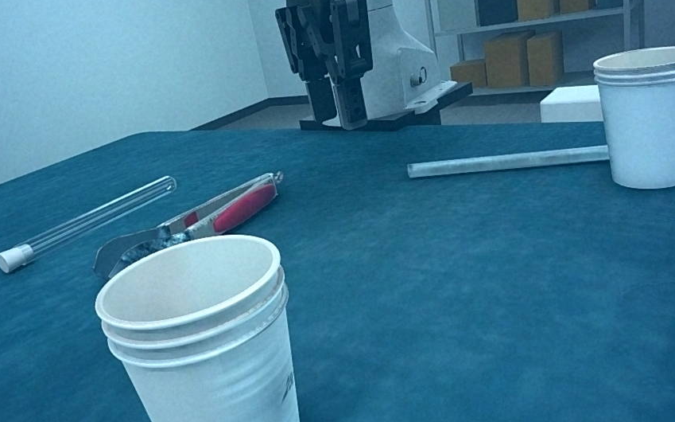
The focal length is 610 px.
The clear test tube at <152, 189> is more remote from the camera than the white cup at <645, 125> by 0.225 meters.
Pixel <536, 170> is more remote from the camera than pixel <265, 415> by 0.319 meters.
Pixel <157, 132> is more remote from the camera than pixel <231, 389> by 0.879 meters.
